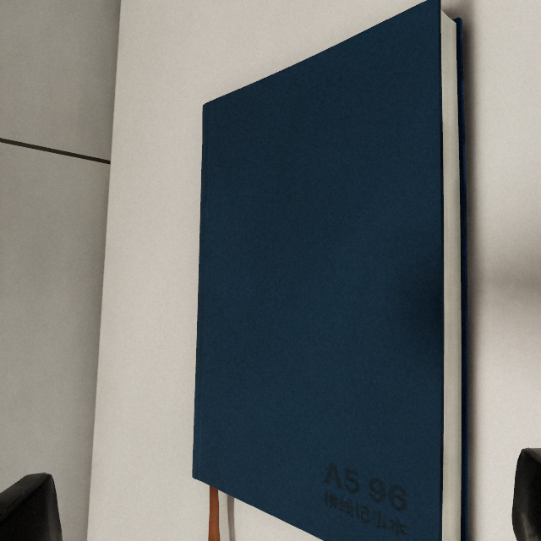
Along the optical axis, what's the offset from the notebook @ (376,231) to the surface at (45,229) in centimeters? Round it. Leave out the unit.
19
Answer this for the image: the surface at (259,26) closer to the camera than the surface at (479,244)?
no
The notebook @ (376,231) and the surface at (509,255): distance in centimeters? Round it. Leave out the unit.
5
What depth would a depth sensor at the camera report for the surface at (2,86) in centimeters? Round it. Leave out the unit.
36
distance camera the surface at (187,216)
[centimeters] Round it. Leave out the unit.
33
